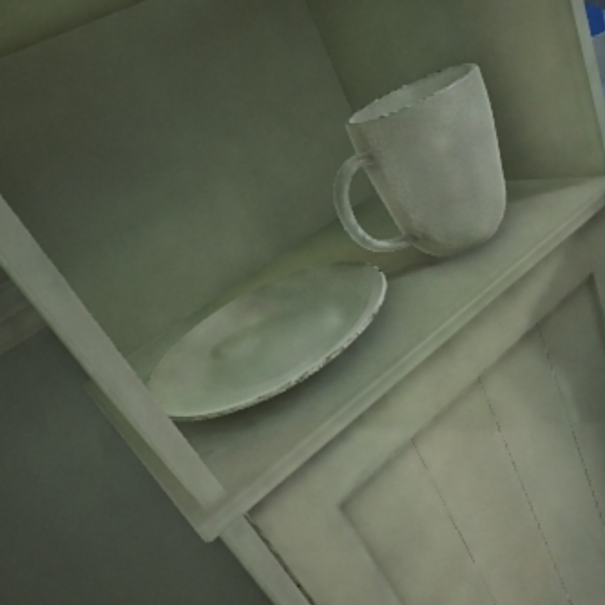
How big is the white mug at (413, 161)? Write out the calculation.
Actual size ≈ 12.9 cm
Opposite edges: (400, 86), (431, 254)
Size in the image = √((431 − 400)² + (254 − 86)²) = 171 px
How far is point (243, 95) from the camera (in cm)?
55.4
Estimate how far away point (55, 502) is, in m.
0.557
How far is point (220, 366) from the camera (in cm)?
42.6
